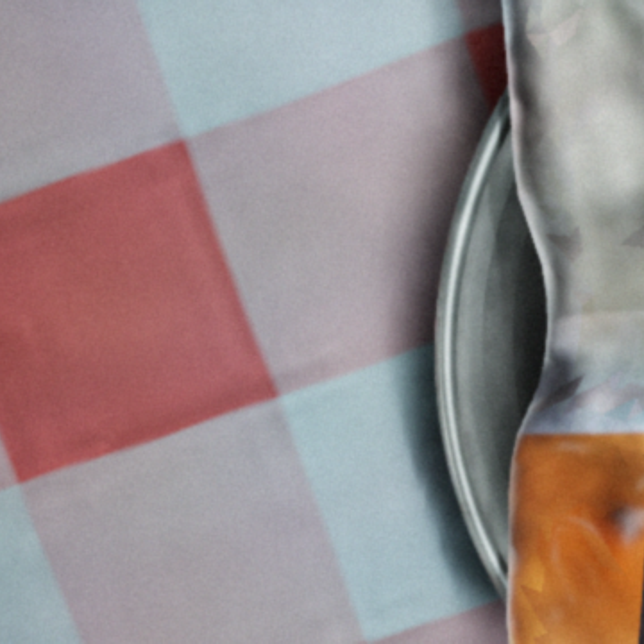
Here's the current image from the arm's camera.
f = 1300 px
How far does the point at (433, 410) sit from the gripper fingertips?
9.5 cm
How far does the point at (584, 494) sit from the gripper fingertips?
7.9 cm
